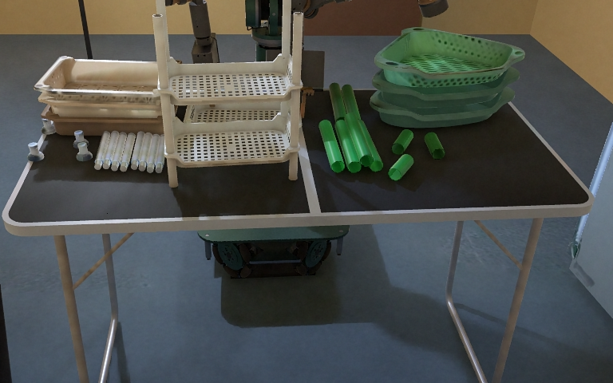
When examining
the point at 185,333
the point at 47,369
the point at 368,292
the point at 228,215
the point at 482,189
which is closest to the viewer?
the point at 228,215

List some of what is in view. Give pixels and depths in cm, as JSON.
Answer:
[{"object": "long green tube", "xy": [363, 144], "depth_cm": 135.6}, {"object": "white tube", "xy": [152, 159], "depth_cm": 133.3}, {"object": "beige tray", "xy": [95, 108], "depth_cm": 139.5}]

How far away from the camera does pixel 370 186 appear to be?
1.309 m

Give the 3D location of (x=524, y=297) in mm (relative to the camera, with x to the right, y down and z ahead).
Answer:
(759, 368, 2139)

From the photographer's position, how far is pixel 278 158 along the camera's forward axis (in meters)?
1.273

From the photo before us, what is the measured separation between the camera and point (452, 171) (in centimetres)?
137.5

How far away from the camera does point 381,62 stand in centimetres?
144.3

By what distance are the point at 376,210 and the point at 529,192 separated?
34.6cm

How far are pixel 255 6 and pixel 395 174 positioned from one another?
0.708 metres

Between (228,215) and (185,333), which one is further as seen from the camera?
(185,333)

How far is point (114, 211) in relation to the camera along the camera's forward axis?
1.199 meters

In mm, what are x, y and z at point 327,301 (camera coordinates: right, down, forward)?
(72, 372, 2084)

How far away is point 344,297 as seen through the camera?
6.901 ft

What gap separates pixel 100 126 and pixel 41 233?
0.350 m

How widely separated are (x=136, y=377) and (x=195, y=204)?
2.652 ft

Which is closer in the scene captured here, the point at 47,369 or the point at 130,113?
the point at 130,113

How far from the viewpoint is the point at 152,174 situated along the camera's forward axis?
4.313 feet

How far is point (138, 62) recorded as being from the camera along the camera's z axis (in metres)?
1.503
